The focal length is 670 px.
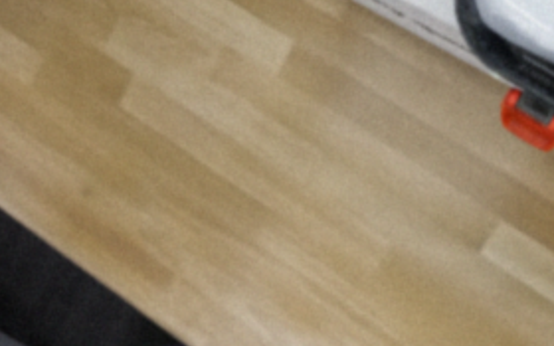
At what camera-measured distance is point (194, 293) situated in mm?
504

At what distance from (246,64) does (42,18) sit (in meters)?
0.171

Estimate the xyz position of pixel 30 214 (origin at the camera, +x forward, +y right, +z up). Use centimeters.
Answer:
(56.0, -18.7, -3.4)

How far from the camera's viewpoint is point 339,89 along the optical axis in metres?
0.466

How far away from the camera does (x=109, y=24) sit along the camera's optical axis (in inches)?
21.14

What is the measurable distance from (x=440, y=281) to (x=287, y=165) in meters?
0.134

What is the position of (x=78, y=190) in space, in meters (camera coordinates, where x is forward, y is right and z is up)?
(0.544, -0.147, -0.015)

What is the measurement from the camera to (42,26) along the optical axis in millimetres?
559

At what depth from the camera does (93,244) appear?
0.538 m

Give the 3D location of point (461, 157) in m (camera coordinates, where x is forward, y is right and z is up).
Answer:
(0.431, 0.121, 0.011)

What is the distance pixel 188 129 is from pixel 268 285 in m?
0.127

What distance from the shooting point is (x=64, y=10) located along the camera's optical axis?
55.2cm

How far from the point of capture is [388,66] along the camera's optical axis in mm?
453

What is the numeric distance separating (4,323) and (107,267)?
0.112 meters

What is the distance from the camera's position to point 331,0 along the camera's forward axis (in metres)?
0.470

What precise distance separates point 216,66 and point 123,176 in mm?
110

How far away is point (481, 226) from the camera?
1.392 ft
